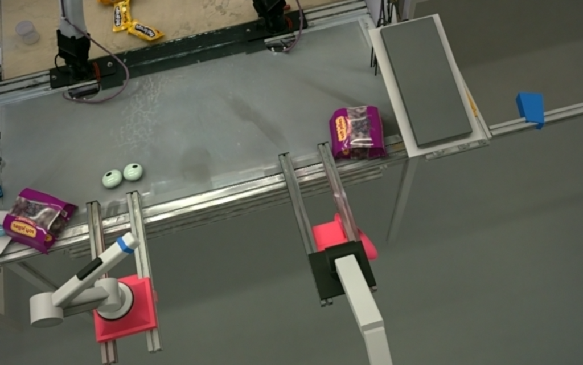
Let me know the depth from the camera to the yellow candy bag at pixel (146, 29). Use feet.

about 6.0 ft

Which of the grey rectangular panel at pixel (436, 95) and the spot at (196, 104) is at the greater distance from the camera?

the spot at (196, 104)

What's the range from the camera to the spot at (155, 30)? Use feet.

about 6.0 ft

